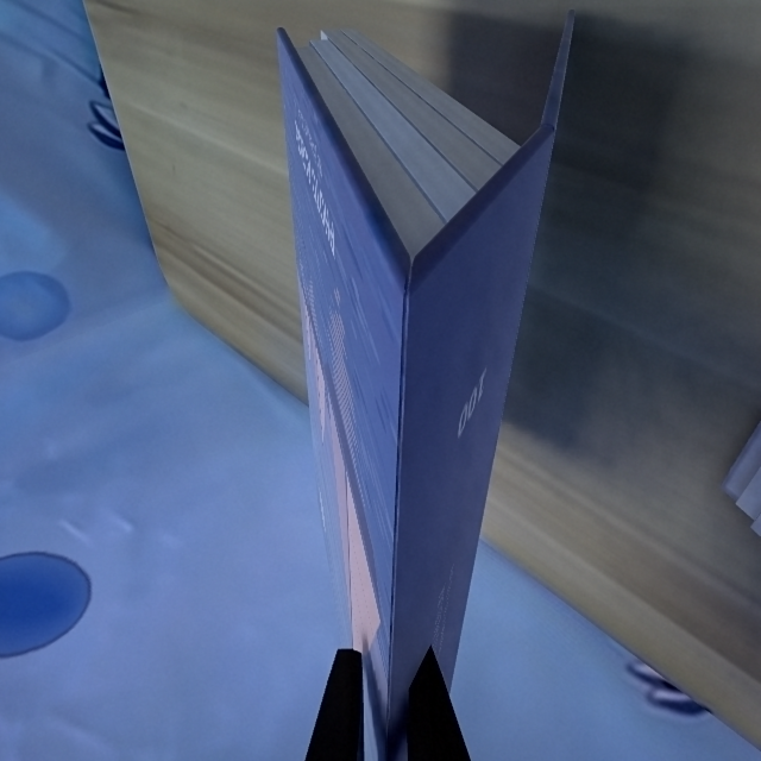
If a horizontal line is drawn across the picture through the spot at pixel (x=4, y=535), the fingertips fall below it.
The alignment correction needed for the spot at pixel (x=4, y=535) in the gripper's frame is 217 mm to the left and 108 mm down.
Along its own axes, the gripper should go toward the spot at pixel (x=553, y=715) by 82 mm to the right and 156 mm down.
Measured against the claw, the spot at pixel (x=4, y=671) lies left.
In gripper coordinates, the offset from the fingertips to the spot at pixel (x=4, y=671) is 181 mm to the left, 133 mm down and 121 mm forward.
